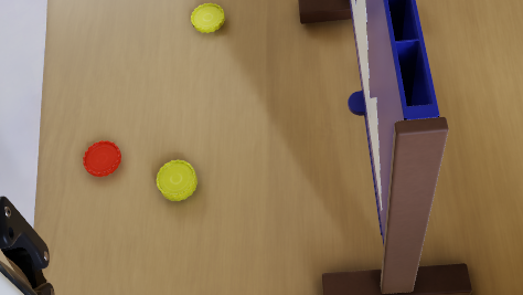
Input: Looking at the yellow disc at pixel (205, 12), how wide is it?
Output: Around 3.3 centimetres
Input: Please work out how wide the red disc at pixel (96, 154) is.
Output: Around 3.1 centimetres
Input: how far is the yellow disc at pixel (205, 12) from the red disc at pixel (96, 154) in real life
Output: Around 16.9 centimetres
Input: how far away is the red disc at pixel (96, 154) from the camera in this shot
Output: Around 58.4 centimetres
